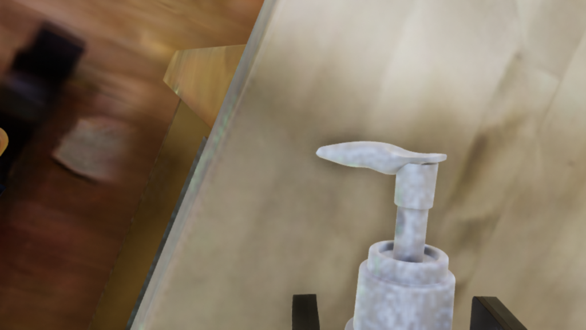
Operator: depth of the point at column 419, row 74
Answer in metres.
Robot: 0.200m from the camera.
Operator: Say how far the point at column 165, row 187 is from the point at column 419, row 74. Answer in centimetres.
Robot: Estimated: 66.1cm.
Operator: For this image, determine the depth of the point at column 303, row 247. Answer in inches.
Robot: Somewhere near 7.9in.
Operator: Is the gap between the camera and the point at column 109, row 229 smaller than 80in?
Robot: yes
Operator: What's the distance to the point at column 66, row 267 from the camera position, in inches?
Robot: It's about 41.5in away.
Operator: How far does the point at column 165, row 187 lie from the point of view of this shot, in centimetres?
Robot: That's 81.5cm.
